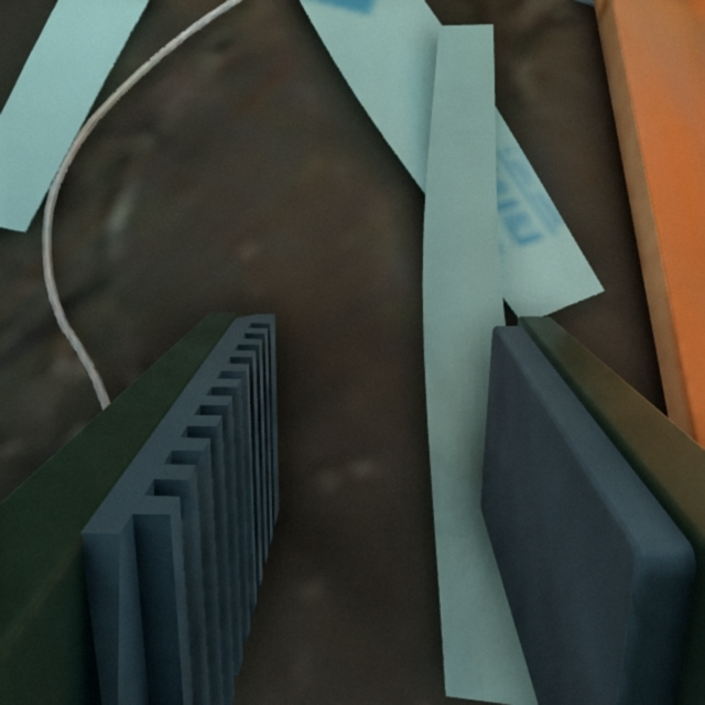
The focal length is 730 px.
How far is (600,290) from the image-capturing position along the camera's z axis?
0.103 meters

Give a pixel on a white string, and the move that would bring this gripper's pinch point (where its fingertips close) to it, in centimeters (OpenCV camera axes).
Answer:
(47, 279), offset (-4.6, -1.8, 2.1)

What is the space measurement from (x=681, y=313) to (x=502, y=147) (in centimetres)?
3.7

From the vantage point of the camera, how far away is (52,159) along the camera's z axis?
4.42 inches

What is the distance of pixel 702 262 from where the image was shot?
0.319 feet

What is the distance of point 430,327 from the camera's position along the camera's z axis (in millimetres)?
100

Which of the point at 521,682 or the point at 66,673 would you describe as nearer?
the point at 66,673

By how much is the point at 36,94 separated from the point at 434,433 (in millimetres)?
84

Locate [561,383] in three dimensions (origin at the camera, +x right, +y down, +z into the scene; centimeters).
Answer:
(1.7, 0.3, 6.1)

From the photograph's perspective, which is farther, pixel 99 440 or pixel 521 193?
pixel 521 193

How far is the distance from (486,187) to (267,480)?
55 millimetres

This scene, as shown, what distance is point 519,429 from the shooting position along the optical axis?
65mm

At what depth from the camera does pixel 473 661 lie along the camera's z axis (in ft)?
0.276

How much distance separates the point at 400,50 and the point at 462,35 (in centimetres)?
1.0

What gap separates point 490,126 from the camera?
0.109 meters

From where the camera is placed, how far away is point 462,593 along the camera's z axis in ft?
0.285

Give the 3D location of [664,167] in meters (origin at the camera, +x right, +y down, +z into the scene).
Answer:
(0.044, -0.026, 0.103)

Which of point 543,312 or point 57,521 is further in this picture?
point 543,312
